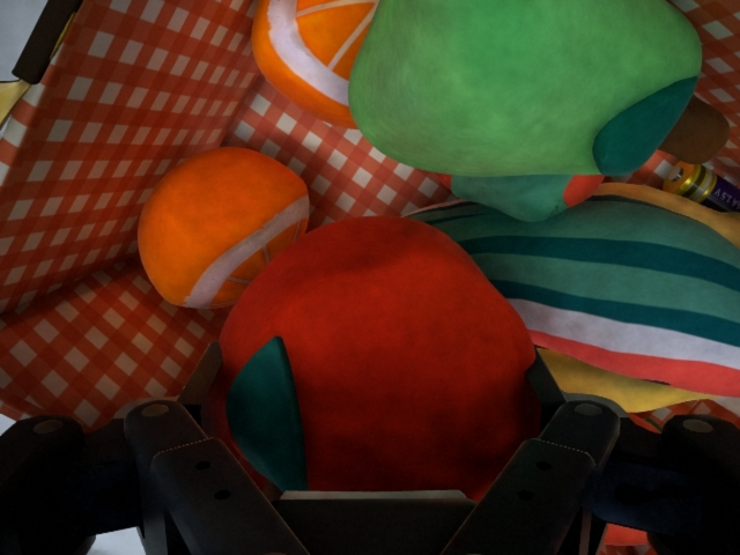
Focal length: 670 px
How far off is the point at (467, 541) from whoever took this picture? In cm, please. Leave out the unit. 8.8
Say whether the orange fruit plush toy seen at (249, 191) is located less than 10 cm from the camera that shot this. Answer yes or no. No.
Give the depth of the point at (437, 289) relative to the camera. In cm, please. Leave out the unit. 14.6
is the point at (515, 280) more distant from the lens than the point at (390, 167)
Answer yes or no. No.
